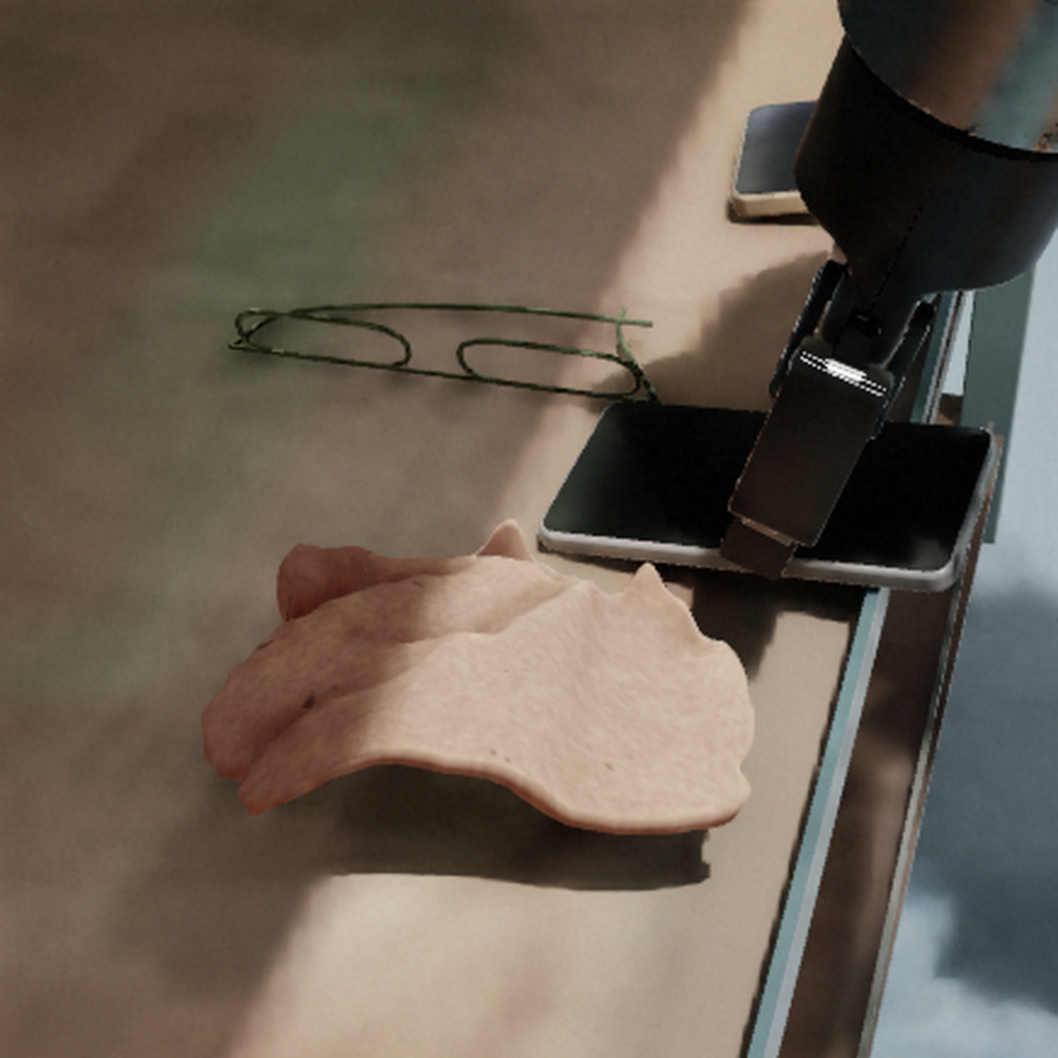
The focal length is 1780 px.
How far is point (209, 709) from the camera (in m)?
0.486
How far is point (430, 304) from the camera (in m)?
0.698
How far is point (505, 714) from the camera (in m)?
0.474
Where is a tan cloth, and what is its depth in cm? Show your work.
Position in the image: (564, 717)
Edges: (245, 660), (747, 686)
Span in the image = sqrt((747 - 245)^2 + (686 - 660)^2) = 503 px
True span: about 13.9 cm
Depth = focal length * true span / span in the image = 1780 * 13.9 / 503 = 49.2 cm
